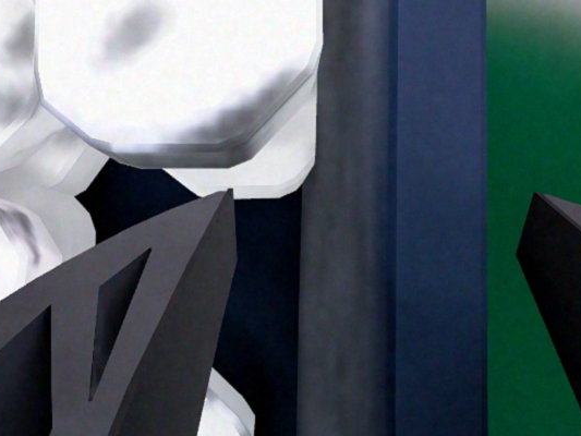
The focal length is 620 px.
Operator: So which is further, the spot at x=385, y=253 or the spot at x=119, y=188?
a) the spot at x=385, y=253
b) the spot at x=119, y=188
Robot: b) the spot at x=119, y=188
Operator: Could you tell me how far apart the spot at x=275, y=64 and the spot at x=10, y=233 really are?
a) 2.5 cm
b) 10.8 cm
c) 5.1 cm
Robot: c) 5.1 cm
Operator: i need the depth for the spot at x=317, y=413
a) 18.3 cm
b) 53.9 cm
c) 31.4 cm
d) 10.7 cm
Robot: d) 10.7 cm
Operator: What's the depth to the spot at x=275, y=64?
a) 1.8 cm
b) 3.0 cm
c) 5.0 cm
d) 8.3 cm
Robot: d) 8.3 cm
Operator: The spot at x=485, y=412 closer than 20 cm to the lens?
a) Yes
b) No
Robot: a) Yes
